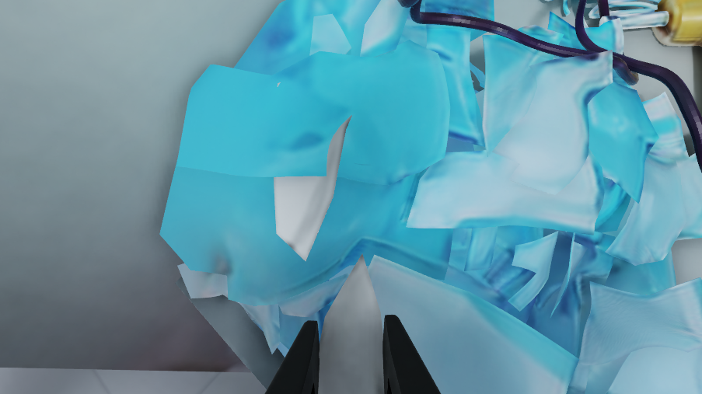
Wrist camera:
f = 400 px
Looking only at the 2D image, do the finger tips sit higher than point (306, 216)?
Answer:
No.
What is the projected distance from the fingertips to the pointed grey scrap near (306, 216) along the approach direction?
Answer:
It's 4.3 centimeters.
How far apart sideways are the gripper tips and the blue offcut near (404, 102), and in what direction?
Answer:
Just about 2.0 centimeters right.
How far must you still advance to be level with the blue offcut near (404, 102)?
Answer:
The blue offcut near (404, 102): 7.7 centimeters.
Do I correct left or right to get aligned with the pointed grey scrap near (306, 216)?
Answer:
Left, no doubt.
